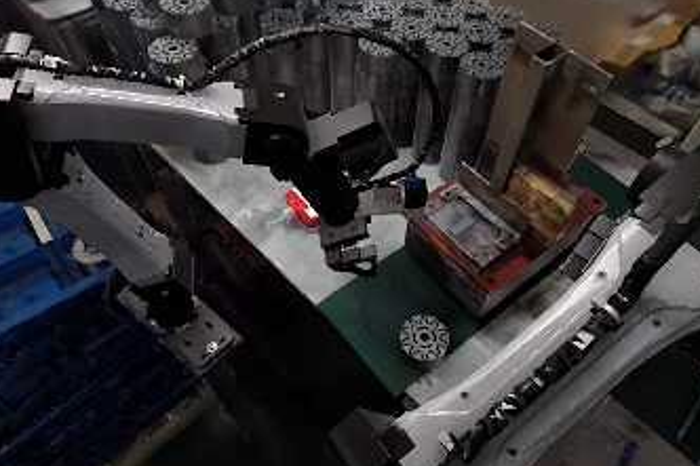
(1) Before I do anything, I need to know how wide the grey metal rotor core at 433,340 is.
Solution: 0.076 m.
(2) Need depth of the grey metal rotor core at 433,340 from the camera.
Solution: 0.756 m.
